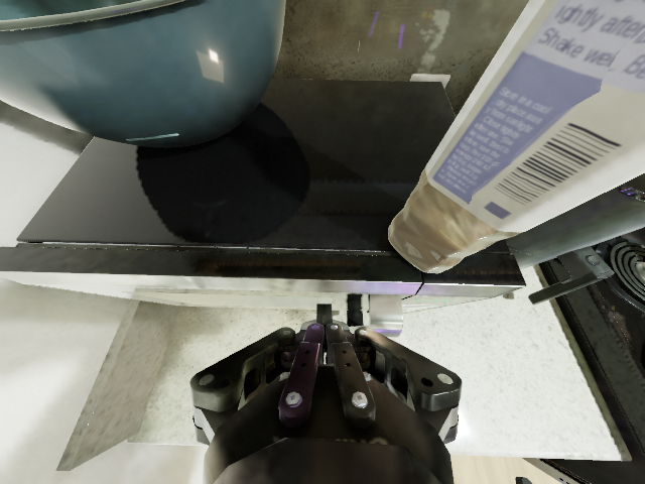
### From the camera, how far is point (561, 349) (inches)? A rough figure will do.
~15 in

### which is nearer, point (41, 406) or point (442, 1)
point (41, 406)

### Can you tell how far point (273, 31) is from the camera (inches)? A rough figure will do.
~6 in

### Given point (361, 361) and point (365, 455), return the one farther from the camera.
point (361, 361)

### Estimate depth: point (554, 340). (in inches) A rough figure will do.
~16 in

### dist point (273, 31) to point (442, 1) (inches)? A rough figure will do.
~11 in

